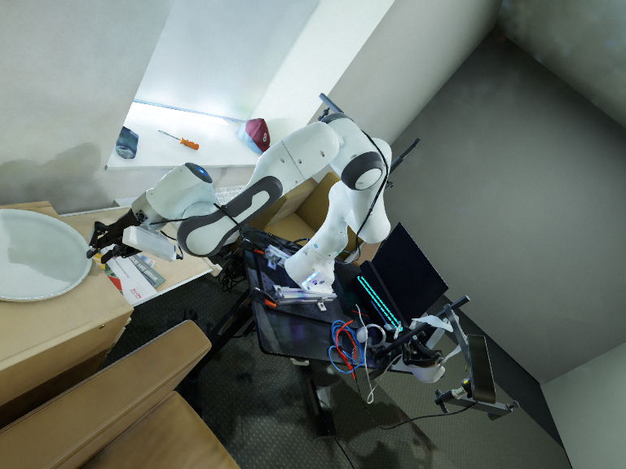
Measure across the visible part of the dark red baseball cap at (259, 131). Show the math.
Actual size ≈ 18.7 cm
Edge pixels: (250, 119), (269, 144)
Apparent size = √((269 − 250)² + (144 − 119)²) = 31 px
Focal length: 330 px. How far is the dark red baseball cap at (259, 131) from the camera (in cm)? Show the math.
Distance from the camera = focal length × actual size / apparent size = 330 × 18.7 / 31 = 199.1 cm
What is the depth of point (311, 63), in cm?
194.3
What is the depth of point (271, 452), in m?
1.55
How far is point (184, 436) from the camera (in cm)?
91.0
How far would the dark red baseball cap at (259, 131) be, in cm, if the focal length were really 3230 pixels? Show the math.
Distance from the camera = focal length × actual size / apparent size = 3230 × 18.7 / 31 = 1948.4 cm
